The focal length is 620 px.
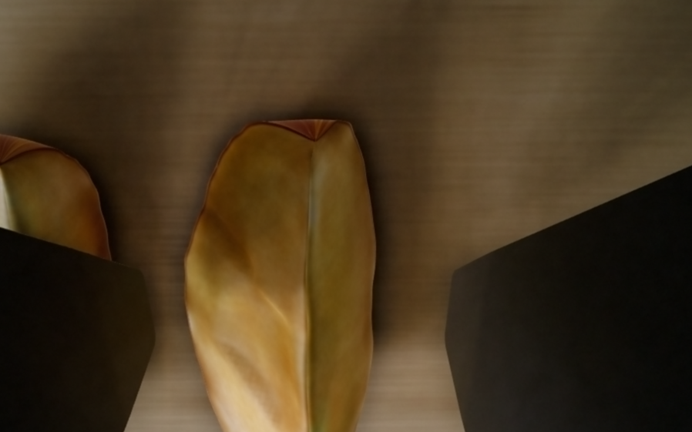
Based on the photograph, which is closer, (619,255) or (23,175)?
(619,255)

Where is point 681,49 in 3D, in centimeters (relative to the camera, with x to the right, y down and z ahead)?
(4.0, -2.0, 7.5)

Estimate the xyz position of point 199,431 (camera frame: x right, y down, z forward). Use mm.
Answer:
(-26, 39, 110)

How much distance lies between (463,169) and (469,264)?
0.066 ft

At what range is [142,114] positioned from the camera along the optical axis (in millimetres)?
78

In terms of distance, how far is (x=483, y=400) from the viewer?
62mm

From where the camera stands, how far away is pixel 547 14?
0.073 metres

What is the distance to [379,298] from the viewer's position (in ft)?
0.310

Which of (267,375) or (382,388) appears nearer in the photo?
(267,375)

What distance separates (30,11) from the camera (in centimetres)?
7.1

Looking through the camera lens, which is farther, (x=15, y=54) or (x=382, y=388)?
(x=382, y=388)

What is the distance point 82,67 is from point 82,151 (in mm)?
12

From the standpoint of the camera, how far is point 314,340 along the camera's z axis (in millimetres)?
73

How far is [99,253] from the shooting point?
8.2 cm

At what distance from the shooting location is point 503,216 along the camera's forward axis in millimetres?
87

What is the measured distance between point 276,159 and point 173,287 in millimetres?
38
